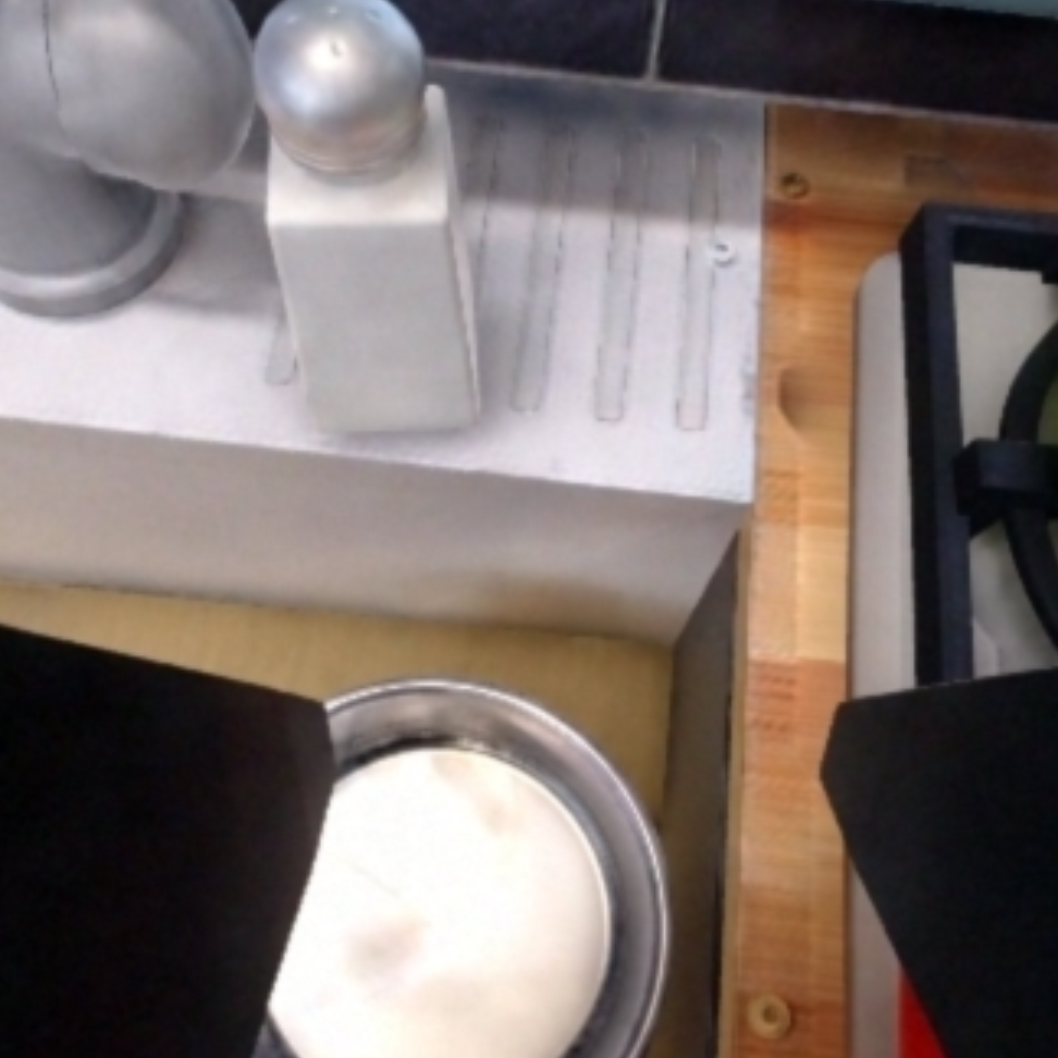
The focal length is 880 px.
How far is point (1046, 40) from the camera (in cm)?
20.2
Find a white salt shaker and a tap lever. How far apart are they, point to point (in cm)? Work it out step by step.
White salt shaker: at (370, 168), depth ≈ 13.2 cm
Tap lever: at (125, 37), depth ≈ 14.8 cm
Gap across the image ≈ 5.3 cm
Depth gap = 14.8 - 13.2 = 1.6 cm
Total distance = √(gap across the image² + depth gap²) = √(5.3² + 1.6²) = 5.5 cm
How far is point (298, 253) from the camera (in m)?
0.14
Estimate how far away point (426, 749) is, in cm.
21.1
